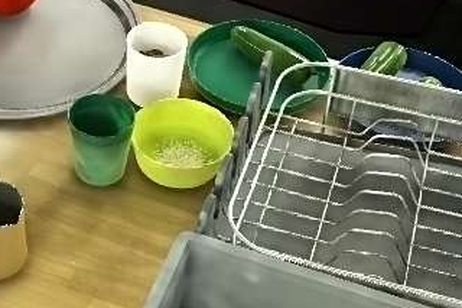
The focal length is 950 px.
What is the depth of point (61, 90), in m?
1.193
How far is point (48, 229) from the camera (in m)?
1.039
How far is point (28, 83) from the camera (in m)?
1.200
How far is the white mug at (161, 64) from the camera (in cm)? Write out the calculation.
Actual span ≈ 6.8 cm
Edges: (127, 64), (183, 64)
Apparent span = 183 - 127 = 56 px
Distance from the camera = focal length * actual span / apparent span = 950 * 6.8 / 56 = 115.4 cm
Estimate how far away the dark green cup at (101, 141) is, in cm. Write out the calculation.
Actual span ≈ 10.3 cm
Edges: (101, 94), (101, 186)
Apparent span = 186 - 94 = 92 px
Distance from the camera = focal length * actual span / apparent span = 950 * 10.3 / 92 = 106.4 cm
